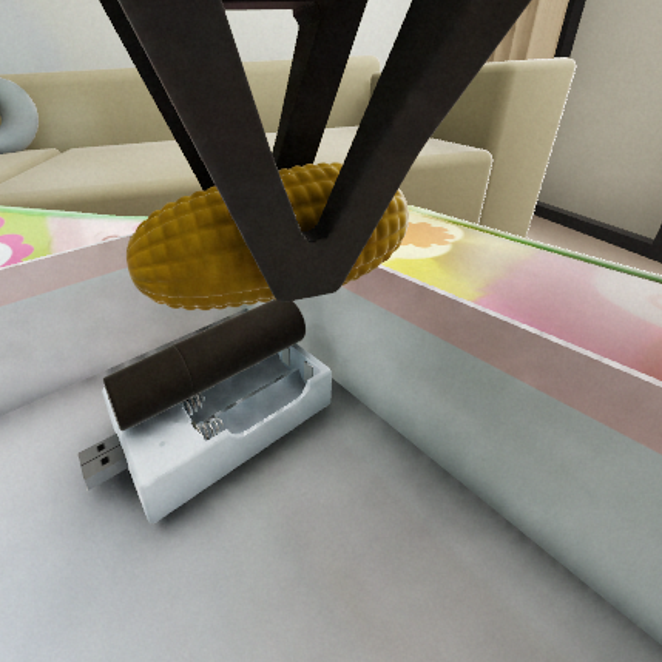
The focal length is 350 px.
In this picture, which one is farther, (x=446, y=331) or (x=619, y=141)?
(x=619, y=141)

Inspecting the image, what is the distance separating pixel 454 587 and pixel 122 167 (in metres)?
1.03

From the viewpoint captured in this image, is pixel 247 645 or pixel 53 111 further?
pixel 53 111

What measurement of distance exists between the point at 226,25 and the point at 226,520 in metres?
0.13

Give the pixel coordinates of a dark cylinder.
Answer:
[238,344]

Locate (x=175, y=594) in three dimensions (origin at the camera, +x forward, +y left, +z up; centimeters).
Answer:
(10.7, 4.6, -6.6)

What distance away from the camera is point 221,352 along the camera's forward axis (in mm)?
123

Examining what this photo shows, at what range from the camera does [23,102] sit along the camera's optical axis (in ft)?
2.72

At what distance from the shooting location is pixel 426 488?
14.0 centimetres

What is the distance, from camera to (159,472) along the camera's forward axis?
10.5cm

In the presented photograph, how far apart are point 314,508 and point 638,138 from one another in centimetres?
183.7

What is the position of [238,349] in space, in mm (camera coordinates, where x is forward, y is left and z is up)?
(127, 37, -3)

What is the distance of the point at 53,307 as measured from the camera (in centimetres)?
12.7

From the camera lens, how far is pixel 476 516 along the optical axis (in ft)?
0.44

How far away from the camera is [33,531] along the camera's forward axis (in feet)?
0.36

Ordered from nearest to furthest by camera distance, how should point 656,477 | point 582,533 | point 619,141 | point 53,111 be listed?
point 656,477 < point 582,533 < point 53,111 < point 619,141

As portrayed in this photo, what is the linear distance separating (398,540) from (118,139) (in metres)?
1.58

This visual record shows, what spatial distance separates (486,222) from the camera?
1.09 meters
